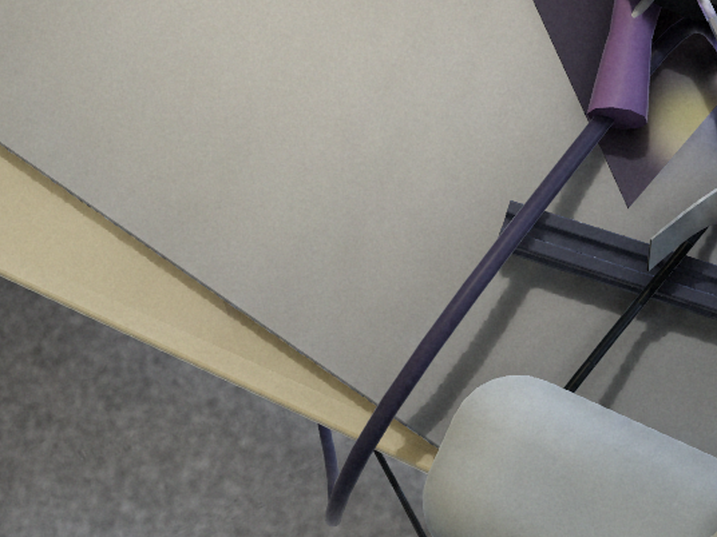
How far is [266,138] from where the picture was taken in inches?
24.23

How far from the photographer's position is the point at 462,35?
619 mm

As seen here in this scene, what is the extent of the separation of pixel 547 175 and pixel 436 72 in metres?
0.080

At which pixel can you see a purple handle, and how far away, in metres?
(621, 72), 0.583 metres

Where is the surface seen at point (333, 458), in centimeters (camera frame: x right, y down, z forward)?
(-1.7, 13.1, 89.2)

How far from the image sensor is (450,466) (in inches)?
19.48

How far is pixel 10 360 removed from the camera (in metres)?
1.348

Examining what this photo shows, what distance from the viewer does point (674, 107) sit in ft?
1.982

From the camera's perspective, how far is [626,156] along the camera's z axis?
601 millimetres

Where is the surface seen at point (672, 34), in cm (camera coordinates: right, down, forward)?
(14.7, -11.0, 60.2)

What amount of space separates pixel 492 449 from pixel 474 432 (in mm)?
11

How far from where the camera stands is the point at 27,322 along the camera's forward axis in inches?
53.32

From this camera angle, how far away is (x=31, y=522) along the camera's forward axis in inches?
51.75

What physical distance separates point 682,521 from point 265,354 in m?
0.215

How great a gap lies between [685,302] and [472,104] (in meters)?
0.136
